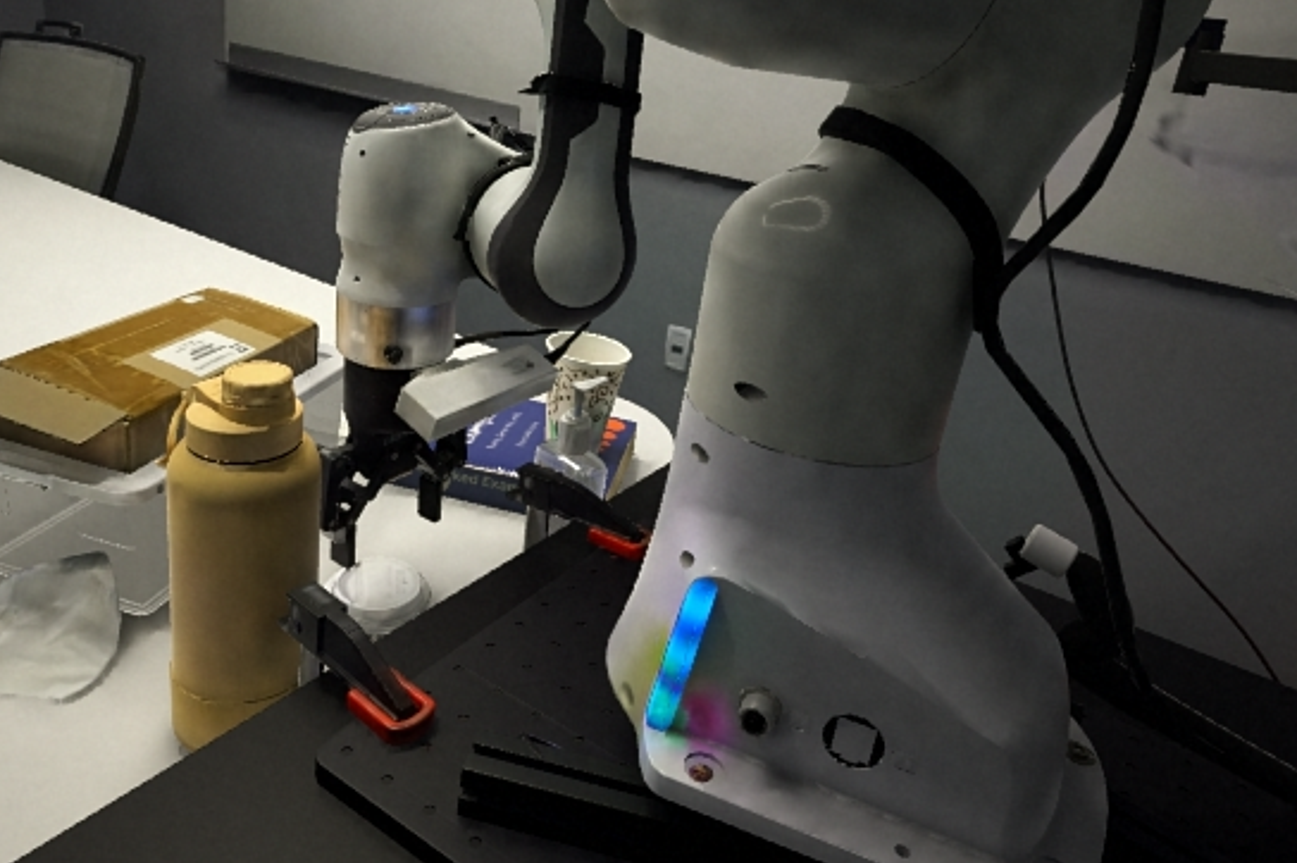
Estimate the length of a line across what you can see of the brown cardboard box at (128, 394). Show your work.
True size ~ 27.6 cm
Edge pixels: (4, 438), (319, 327)
Apparent size = sqrt((319 - 4)**2 + (438 - 327)**2) = 334 px
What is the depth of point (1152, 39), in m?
0.277
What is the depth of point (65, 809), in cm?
55.1
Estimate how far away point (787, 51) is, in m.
0.312
